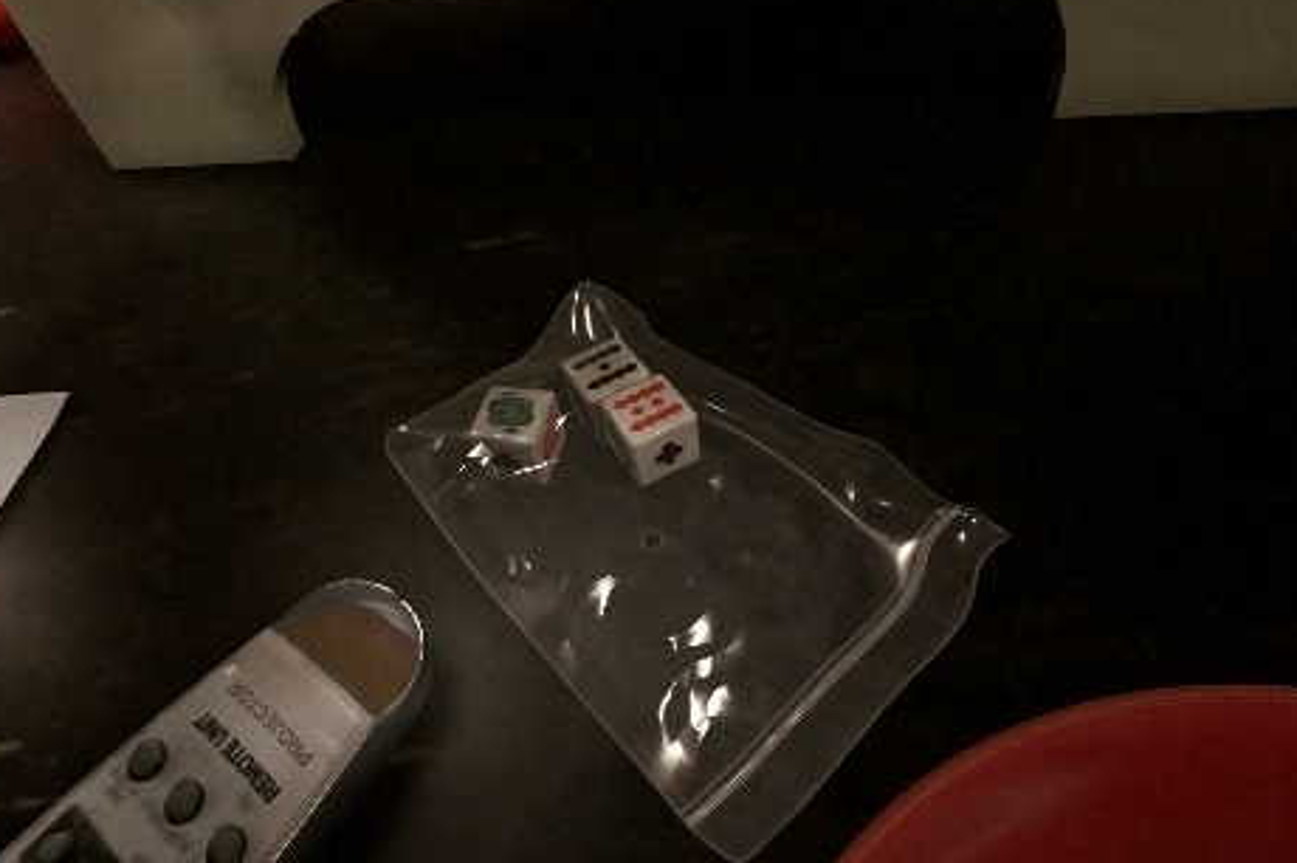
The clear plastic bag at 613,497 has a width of 103 mm.
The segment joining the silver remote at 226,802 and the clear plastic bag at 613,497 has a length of 84 mm.
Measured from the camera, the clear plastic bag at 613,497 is 148 mm away.
